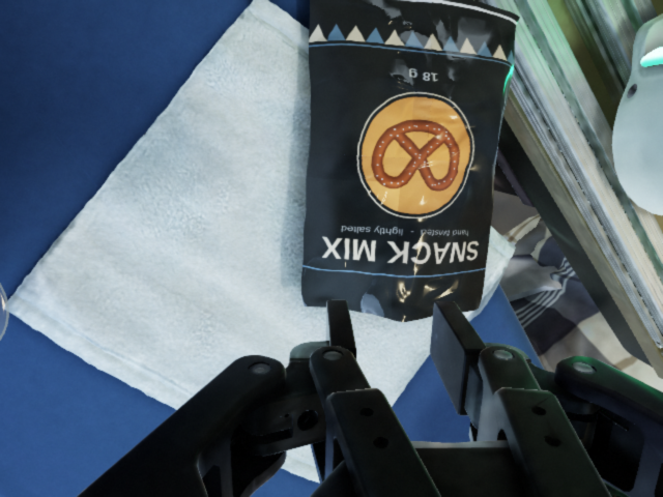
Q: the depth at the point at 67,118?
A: 246 millimetres.
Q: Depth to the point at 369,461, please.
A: 81 millimetres.
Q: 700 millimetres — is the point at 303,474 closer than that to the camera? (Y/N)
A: Y.
